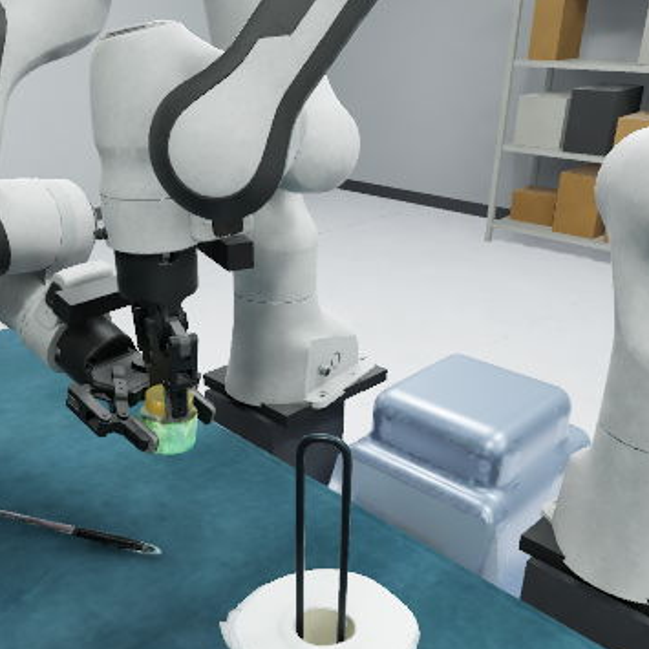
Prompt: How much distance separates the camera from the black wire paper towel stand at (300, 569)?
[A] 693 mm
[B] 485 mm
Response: B

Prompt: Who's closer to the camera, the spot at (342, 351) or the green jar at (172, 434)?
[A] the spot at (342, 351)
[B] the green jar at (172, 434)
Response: B

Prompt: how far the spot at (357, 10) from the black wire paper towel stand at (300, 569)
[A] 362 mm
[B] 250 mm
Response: A

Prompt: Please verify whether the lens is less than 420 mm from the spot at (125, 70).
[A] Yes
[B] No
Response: B

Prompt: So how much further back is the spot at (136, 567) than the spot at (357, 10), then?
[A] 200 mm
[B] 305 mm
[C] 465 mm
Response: A

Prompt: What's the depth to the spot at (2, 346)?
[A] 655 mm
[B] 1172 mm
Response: B

